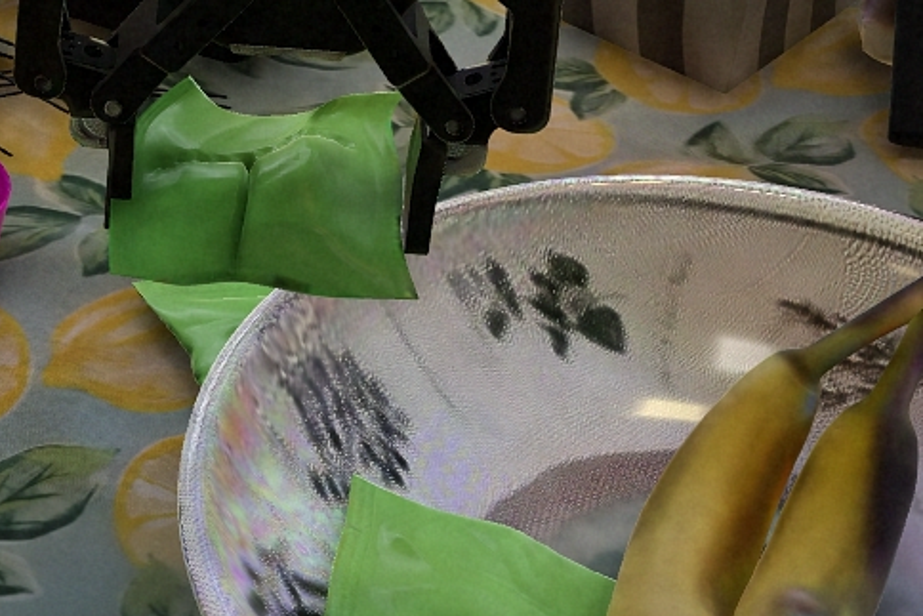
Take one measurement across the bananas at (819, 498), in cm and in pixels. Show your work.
Physical size: about 7.2 cm
Edges: (674, 454), (905, 525)
Size in pixels = sqrt((905 - 674)^2 + (525 - 454)^2) = 242 px
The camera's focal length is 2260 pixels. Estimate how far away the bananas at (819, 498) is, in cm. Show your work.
Depth = focal length * physical size / size in pixels = 2260 * 7.2 / 242 = 67.2 cm
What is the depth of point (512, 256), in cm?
75.5
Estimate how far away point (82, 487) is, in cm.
72.4
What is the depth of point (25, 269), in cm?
81.0
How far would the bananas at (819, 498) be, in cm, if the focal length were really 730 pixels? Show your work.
Depth = focal length * physical size / size in pixels = 730 * 7.2 / 242 = 21.7 cm
